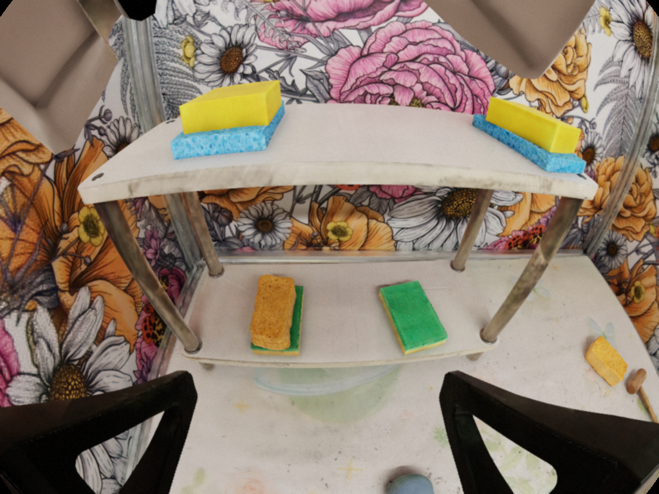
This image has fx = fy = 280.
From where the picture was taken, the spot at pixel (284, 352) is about 35.6 cm away.
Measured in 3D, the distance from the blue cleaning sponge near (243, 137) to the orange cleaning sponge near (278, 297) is 24.7 cm.
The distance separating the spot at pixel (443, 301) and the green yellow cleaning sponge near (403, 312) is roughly 8.9 cm.
